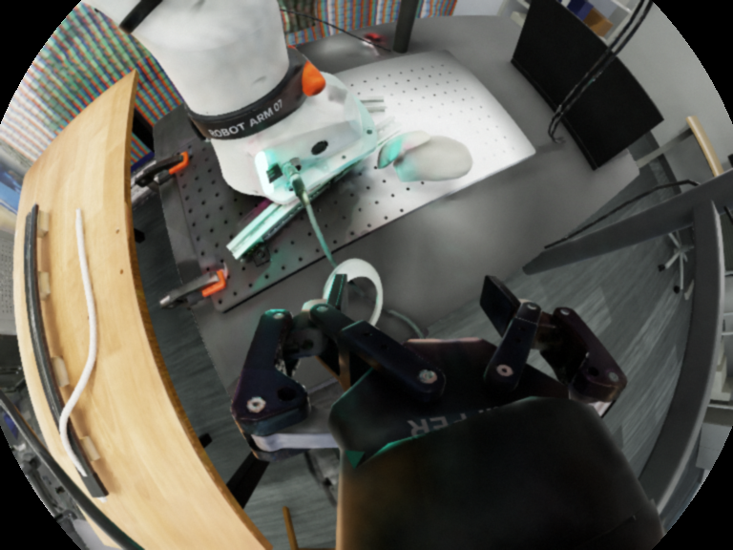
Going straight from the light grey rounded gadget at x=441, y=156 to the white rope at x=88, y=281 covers 0.627 m.
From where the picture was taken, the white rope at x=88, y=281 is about 0.318 m away.
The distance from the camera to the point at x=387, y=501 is 0.036 m.
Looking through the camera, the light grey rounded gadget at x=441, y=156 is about 0.299 m away.
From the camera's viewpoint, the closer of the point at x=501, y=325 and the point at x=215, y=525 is the point at x=501, y=325.
